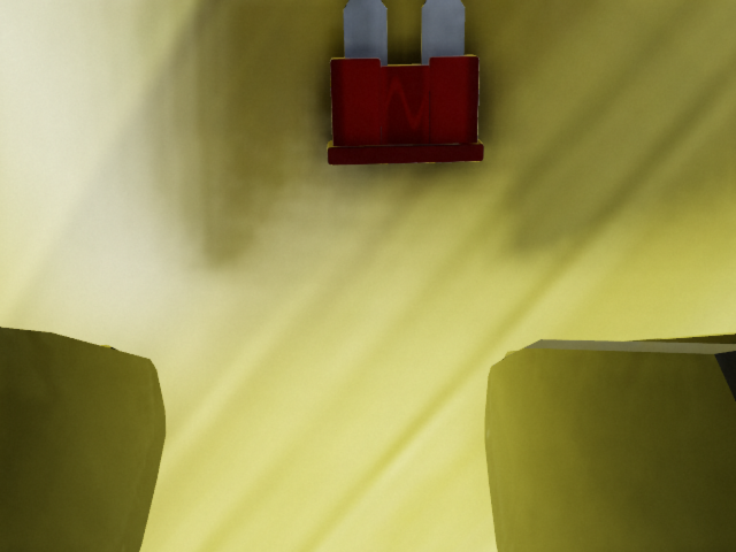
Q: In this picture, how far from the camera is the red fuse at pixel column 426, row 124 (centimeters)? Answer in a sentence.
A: The image puts the red fuse at pixel column 426, row 124 at a depth of 10.2 centimetres.
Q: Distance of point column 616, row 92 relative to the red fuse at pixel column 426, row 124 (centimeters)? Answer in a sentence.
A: Taking depth into account, the red fuse at pixel column 426, row 124 and point column 616, row 92 are 2.5 centimetres apart.
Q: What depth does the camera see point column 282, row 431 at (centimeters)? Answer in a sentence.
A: The distance from the camera to point column 282, row 431 is 12.6 centimetres.
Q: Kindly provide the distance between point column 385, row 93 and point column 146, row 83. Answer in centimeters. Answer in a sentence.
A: The straight-line distance between point column 385, row 93 and point column 146, row 83 is 3.0 centimetres.
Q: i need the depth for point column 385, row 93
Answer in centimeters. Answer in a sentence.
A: Measured from the camera, point column 385, row 93 is 10.1 centimetres away.
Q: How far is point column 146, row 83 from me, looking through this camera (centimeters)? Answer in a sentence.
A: The distance between the lens and point column 146, row 83 is 10.2 centimetres.
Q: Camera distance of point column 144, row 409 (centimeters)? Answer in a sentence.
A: The z-distance from the camera to point column 144, row 409 is 8.5 centimetres.
